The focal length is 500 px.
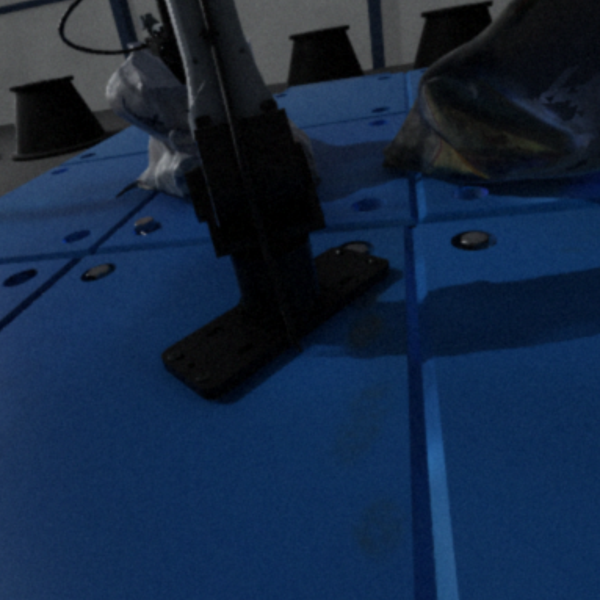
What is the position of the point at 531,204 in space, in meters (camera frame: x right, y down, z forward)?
(0.232, -0.096, 0.503)

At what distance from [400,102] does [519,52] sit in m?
0.660

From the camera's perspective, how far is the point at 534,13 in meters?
0.372

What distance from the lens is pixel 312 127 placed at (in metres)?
0.966

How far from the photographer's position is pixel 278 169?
34.2 centimetres

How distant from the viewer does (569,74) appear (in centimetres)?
39.0

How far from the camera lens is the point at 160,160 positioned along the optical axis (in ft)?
2.500

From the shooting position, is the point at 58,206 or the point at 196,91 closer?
the point at 196,91

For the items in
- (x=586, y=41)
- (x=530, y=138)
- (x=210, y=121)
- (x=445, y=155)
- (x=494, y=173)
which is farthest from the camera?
(x=445, y=155)

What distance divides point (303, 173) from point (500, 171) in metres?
0.259

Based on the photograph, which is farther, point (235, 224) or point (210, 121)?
point (235, 224)

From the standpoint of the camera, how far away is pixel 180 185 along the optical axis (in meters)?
0.664

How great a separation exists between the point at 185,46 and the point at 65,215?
0.519 m

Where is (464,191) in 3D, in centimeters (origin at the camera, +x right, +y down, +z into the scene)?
(18.9, -12.5, 57.3)

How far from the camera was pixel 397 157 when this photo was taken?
2.143 ft

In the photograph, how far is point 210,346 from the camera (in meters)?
0.374

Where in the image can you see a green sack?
(556, 102)

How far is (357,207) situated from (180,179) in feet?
0.788
